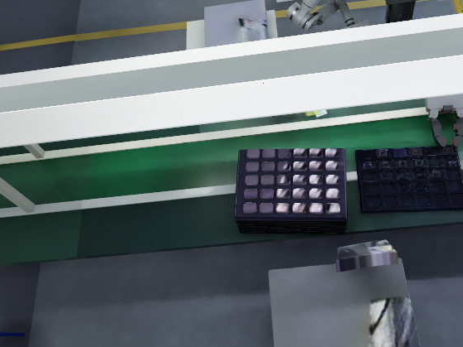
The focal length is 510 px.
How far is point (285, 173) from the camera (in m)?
2.248
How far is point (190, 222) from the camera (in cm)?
241.5
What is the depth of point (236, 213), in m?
2.193
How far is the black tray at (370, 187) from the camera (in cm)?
228.3
